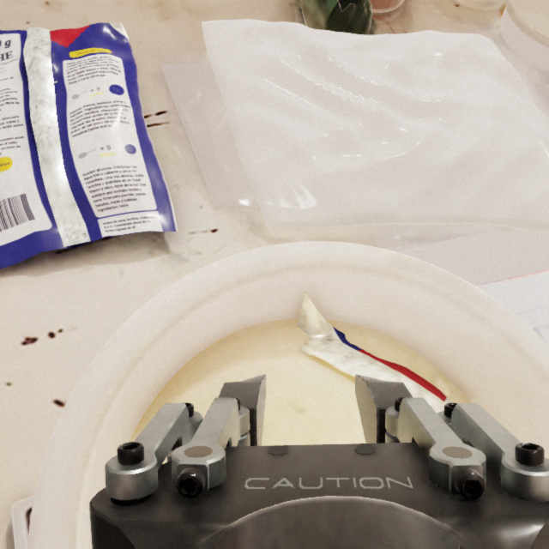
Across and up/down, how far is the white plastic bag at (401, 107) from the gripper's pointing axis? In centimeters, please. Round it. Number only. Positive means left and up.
-9, +15
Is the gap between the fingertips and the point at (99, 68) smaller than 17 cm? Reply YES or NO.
NO
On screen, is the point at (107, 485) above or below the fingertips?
below
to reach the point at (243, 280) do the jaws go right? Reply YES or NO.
NO
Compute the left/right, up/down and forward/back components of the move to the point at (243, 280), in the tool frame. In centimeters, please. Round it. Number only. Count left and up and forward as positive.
+3, +3, +6
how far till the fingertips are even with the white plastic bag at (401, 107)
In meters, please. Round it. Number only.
0.29
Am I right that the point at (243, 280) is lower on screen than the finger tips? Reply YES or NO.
NO
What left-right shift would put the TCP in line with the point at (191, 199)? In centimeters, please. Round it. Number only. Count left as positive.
+9
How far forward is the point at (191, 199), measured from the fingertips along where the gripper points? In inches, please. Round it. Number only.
9
